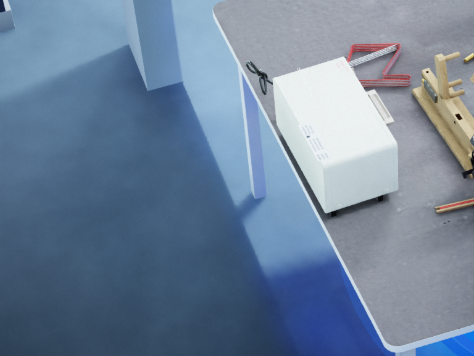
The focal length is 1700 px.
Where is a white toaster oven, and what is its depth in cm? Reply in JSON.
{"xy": [339, 128], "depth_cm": 427.3}
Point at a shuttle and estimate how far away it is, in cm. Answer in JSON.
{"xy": [445, 209], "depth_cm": 431.8}
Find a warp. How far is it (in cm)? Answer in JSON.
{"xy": [387, 78], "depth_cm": 465.5}
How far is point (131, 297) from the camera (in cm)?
520.3
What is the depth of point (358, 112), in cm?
430.5
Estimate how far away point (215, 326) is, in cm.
510.0
